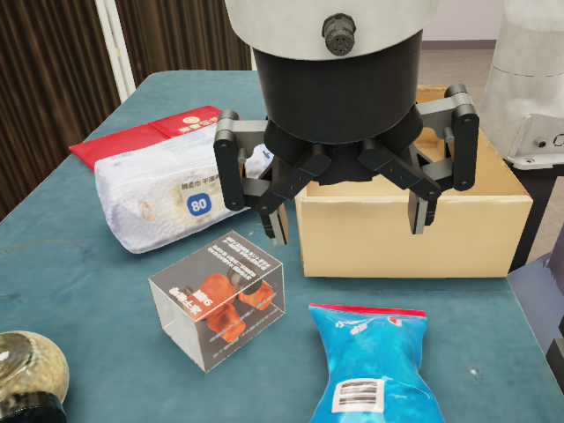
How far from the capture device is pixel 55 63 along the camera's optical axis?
1.192 meters

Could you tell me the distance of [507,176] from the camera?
1.738ft

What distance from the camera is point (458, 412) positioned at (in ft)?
1.296

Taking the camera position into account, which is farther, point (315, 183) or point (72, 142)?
point (72, 142)

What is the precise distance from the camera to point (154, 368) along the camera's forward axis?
1.473ft

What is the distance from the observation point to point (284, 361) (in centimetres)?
44.8

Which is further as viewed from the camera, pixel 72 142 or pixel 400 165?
pixel 72 142

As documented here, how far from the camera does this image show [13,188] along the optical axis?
1174 millimetres

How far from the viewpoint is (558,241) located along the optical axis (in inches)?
27.40

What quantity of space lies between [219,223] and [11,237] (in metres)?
0.294

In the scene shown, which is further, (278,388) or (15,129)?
(15,129)

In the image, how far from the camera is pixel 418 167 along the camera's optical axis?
0.823ft

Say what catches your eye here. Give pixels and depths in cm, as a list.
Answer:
- clear box (206, 300): 42.1 cm

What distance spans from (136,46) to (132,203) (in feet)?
3.332

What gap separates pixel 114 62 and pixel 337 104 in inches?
52.85

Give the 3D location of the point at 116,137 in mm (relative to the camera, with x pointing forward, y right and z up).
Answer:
(887, -326, 145)

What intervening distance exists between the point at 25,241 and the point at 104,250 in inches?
4.77

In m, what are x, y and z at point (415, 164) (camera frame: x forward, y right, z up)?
(0.251, 0.076, 0.027)
